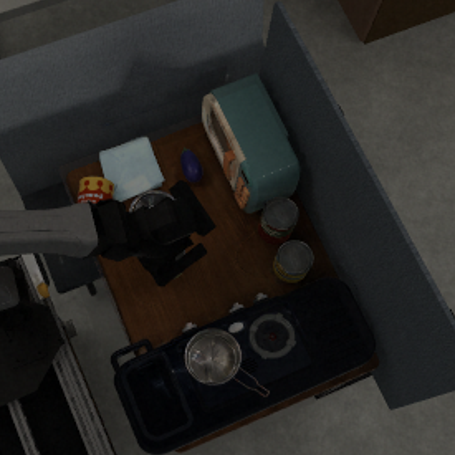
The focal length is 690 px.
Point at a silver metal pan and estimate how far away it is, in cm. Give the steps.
Location: (220, 361)
Edge pixels: (202, 383), (241, 358)
Apparent size = sqrt((241 - 202)^2 + (383 - 358)^2) = 46 px
Actual size ≈ 8.2 cm
Depth = focal length * actual size / apparent size = 690 * 8.2 / 46 = 123.0 cm
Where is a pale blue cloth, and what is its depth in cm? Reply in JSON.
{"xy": [141, 167], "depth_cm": 135.1}
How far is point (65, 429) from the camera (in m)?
1.260
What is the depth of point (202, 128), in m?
1.388
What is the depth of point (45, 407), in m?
1.269
